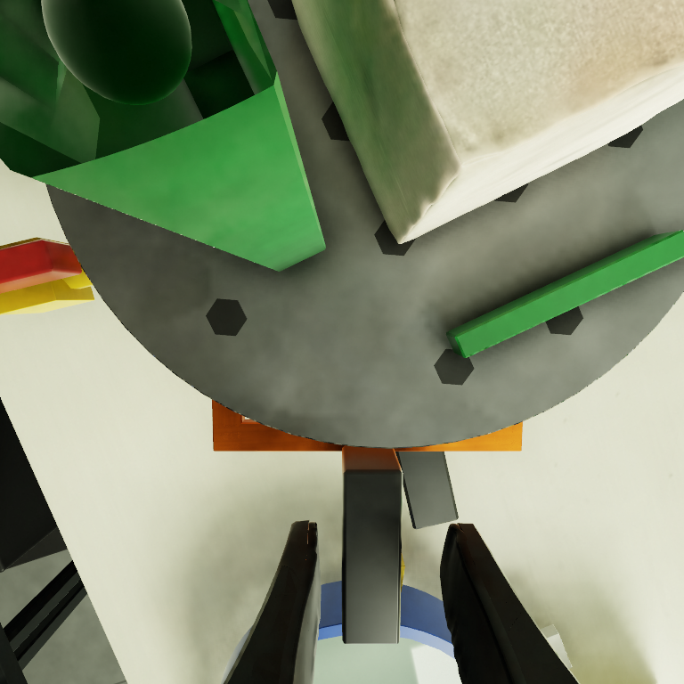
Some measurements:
what depth is point (x=454, y=321) at
In inches, please. Just the number.
2.9

what depth is point (x=122, y=541) at
In inches, please. Just the number.
8.1

what depth is point (x=642, y=629) at
In inches, please. Just the number.
8.3

